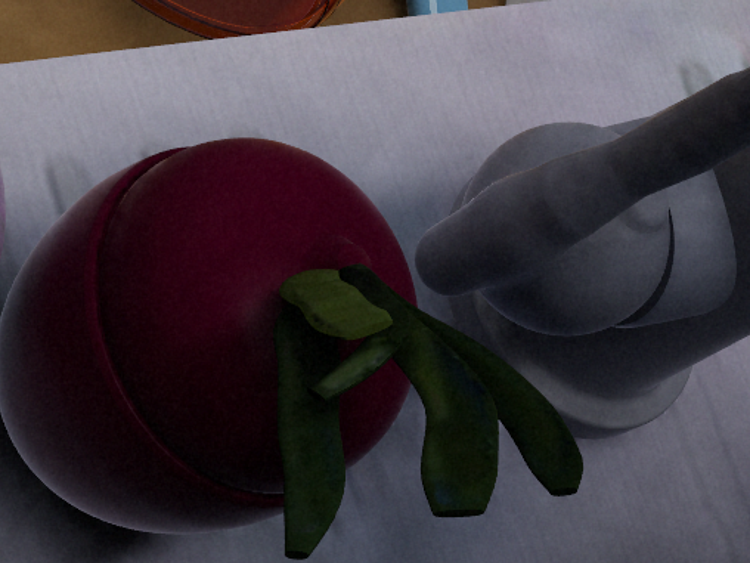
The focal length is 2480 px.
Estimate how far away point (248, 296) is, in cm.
32.4
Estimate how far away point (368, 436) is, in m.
0.337
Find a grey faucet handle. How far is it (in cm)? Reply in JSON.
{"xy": [538, 246], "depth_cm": 36.2}
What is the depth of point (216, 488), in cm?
33.6
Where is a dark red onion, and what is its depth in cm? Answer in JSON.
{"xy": [133, 359], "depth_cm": 32.8}
